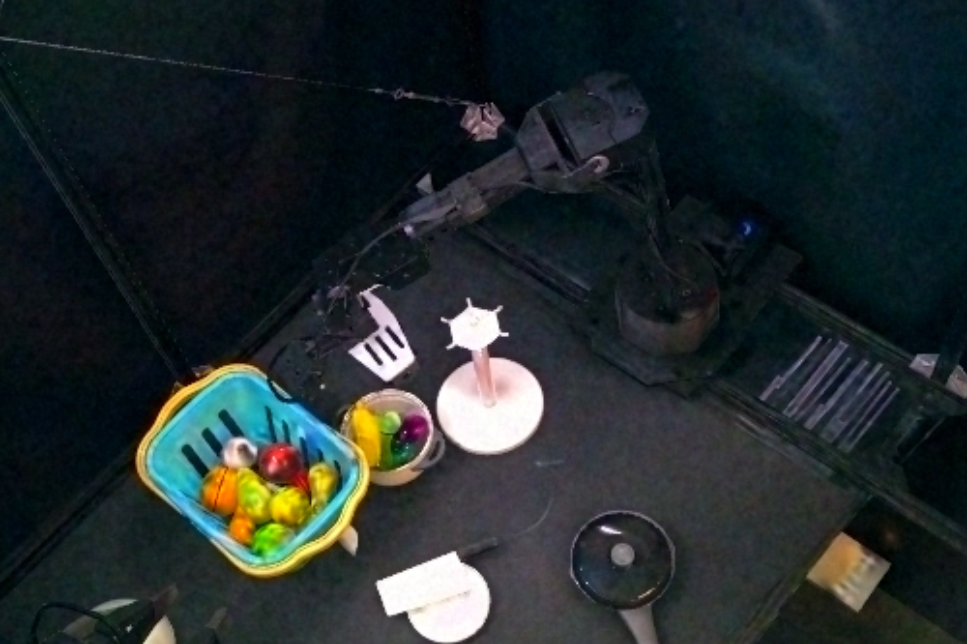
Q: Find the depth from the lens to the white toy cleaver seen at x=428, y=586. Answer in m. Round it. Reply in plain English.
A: Around 1.4 m.
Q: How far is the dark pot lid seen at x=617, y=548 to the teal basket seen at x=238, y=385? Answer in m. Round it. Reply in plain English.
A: It comes to 0.5 m.
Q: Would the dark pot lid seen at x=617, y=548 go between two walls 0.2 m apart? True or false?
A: true
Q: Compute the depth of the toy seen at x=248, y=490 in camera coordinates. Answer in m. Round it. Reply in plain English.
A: 1.4 m or so.
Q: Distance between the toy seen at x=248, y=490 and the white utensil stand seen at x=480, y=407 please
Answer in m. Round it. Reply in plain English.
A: They're about 0.3 m apart.
